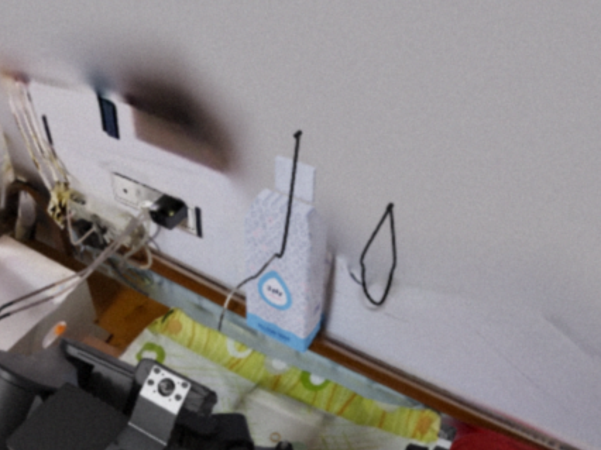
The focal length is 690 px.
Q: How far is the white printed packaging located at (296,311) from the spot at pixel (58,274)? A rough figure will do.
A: about 0.6 m
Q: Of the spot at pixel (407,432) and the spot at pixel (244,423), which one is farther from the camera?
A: the spot at pixel (407,432)
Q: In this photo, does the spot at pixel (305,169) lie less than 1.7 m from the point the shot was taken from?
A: yes
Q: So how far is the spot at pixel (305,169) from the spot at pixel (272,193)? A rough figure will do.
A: about 0.1 m
